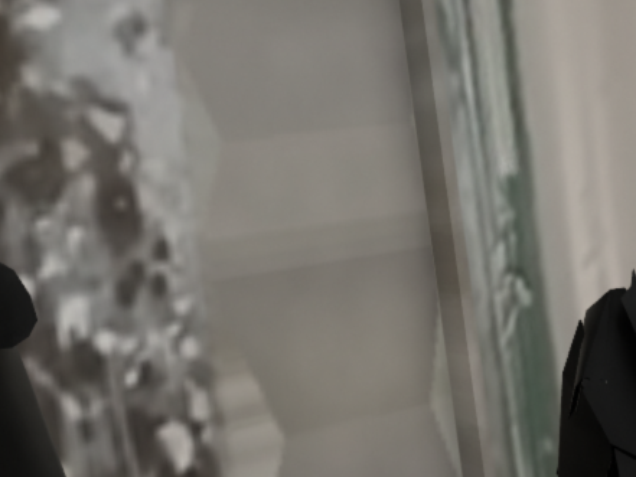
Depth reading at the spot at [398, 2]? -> 229 mm.
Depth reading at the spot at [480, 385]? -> 228 mm.
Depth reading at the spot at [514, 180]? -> 229 mm.
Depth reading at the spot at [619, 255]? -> 238 mm.
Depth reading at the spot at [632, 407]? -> 103 mm.
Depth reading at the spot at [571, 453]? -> 109 mm.
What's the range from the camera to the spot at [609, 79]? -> 236 mm.
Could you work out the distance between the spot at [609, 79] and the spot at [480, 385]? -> 92 mm.
